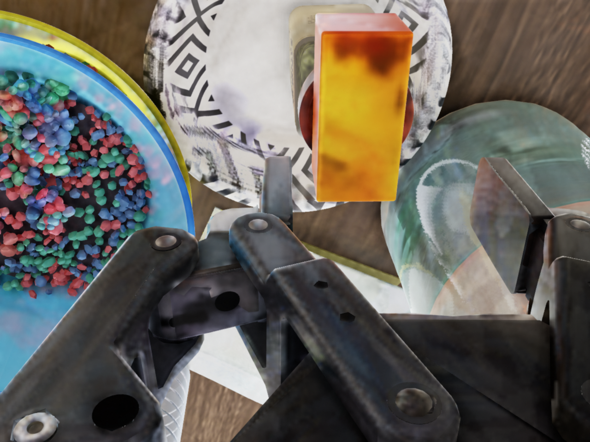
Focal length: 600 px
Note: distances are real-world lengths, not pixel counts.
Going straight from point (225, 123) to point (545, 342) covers 25.6 centimeters.
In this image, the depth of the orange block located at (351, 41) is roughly 18.3 centimeters.
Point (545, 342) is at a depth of 9.7 centimeters.
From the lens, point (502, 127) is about 30.3 centimeters away.
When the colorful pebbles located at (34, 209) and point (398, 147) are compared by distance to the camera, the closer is point (398, 147).
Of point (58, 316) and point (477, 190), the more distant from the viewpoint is point (58, 316).
